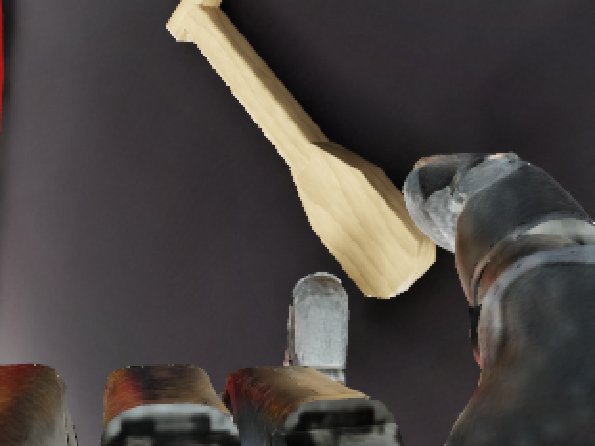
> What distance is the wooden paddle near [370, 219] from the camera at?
151 mm.
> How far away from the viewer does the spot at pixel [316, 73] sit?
169 mm.
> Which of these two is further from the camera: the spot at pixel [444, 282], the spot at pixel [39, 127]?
The spot at pixel [39, 127].
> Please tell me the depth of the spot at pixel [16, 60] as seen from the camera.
285 mm.
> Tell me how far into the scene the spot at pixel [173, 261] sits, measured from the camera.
221 mm.
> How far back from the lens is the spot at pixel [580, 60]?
123 mm.
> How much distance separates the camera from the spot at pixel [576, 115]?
125 mm.
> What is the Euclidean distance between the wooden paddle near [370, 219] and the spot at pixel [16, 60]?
225 mm.
